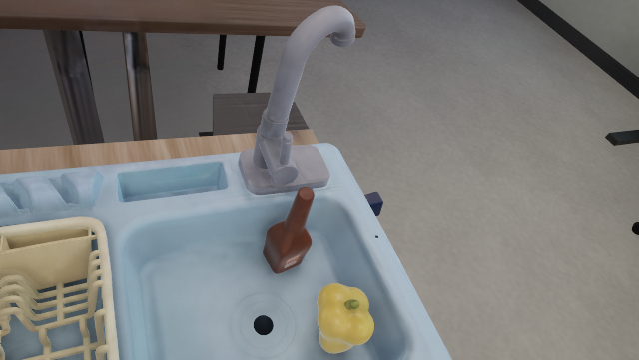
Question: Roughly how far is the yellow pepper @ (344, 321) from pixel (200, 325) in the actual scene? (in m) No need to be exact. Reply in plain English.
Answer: 0.13 m or so.

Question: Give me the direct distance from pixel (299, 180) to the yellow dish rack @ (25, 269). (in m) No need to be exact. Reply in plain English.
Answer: Approximately 0.23 m.

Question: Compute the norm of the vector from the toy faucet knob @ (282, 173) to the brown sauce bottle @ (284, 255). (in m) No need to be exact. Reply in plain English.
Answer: My estimate is 0.08 m.

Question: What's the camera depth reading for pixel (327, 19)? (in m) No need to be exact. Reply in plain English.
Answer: That's 0.31 m.

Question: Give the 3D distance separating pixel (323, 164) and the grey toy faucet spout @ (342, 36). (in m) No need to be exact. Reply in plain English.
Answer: Somewhere around 0.13 m.

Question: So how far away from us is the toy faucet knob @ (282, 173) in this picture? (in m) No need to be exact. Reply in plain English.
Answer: Roughly 0.35 m.

